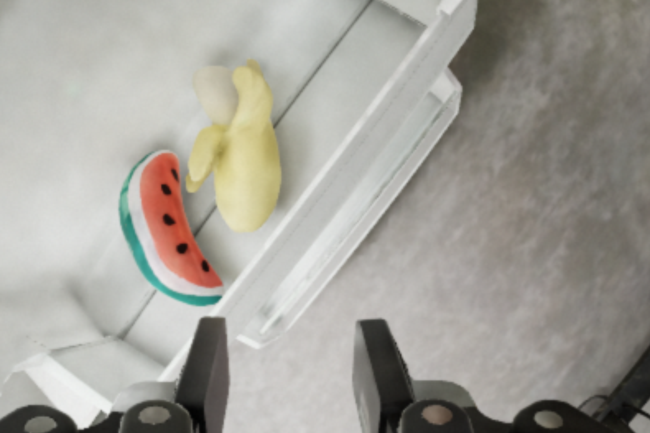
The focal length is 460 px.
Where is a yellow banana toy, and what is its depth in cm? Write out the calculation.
Pixel: (254, 175)
Edge pixels: (233, 70), (233, 230)
Apparent size = 230 - 70 = 160 px
True size: about 11.1 cm
Depth = focal length * true size / apparent size = 460 * 11.1 / 160 = 31.9 cm
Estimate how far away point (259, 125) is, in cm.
31.1
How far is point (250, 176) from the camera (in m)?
0.310
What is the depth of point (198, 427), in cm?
7.4
